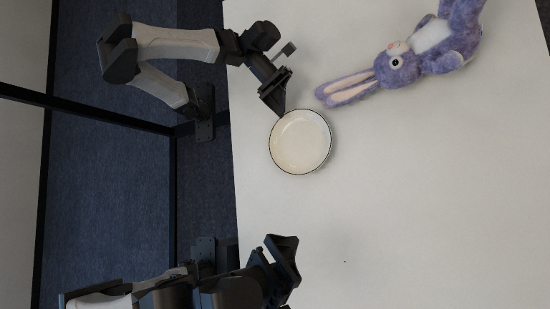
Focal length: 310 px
Tell me how far into the scene the surface at <167, 236> sits, measured from the camera. Give it in metres.
2.06 metres
Tell me how far into the scene the purple rabbit doll at <452, 35> sits, measured from the camera. Give it in metres.
0.64 metres
Tell me how far into the scene the white plate at <298, 131> sits, measured from the camera. Give it in metres.
0.88 metres
Tell me how far into the scene the surface at <126, 85> sits, measured from the camera. Give it in metres.
2.43 metres
Tell me how far into the scene the surface at <335, 139> sits, measured from the camera. Give it in metres.
0.84 metres
Tell me how far into the scene the surface at <159, 207> sits, measured from the camera. Give it in metres.
2.12 metres
How far apart, point to point, are the purple rabbit doll at <452, 35> and the white plate at <298, 131>, in metres?
0.42 metres
the depth at the surface at <426, 300>, in metres?
0.70 metres
